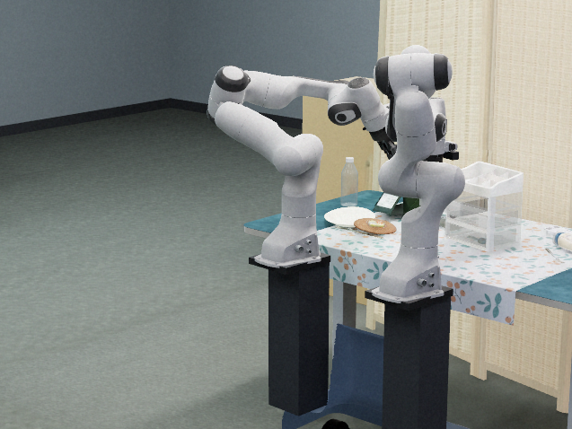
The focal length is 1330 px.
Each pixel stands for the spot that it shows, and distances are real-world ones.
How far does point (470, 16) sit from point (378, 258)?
1187 mm

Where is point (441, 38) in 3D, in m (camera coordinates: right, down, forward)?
(0.604, -0.686, 5.176)

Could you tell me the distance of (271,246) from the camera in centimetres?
420.0

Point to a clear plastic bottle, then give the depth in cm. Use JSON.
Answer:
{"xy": [352, 173], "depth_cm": 495.6}

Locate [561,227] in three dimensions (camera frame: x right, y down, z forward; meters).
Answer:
(0.965, 0.045, 4.643)

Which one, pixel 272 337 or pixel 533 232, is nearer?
pixel 272 337

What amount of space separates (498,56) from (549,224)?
66.2 cm

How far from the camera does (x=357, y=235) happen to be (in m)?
4.593

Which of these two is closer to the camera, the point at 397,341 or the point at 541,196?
the point at 397,341

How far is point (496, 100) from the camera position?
4950 millimetres

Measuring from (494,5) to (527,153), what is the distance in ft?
1.818

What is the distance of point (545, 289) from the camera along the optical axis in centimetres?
400.0

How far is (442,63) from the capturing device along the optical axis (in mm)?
3681

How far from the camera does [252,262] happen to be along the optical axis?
425.2 centimetres

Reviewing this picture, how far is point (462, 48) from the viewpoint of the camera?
507.0cm

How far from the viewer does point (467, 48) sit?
5.047 m

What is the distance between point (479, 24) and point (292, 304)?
141.0 centimetres

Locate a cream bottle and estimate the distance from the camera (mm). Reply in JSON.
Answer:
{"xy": [559, 240], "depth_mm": 4419}

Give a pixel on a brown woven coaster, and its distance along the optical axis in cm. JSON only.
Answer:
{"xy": [391, 227], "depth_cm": 465.6}

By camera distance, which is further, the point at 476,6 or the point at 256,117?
the point at 476,6

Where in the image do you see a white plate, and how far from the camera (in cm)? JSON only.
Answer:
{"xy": [339, 214], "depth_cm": 484.8}
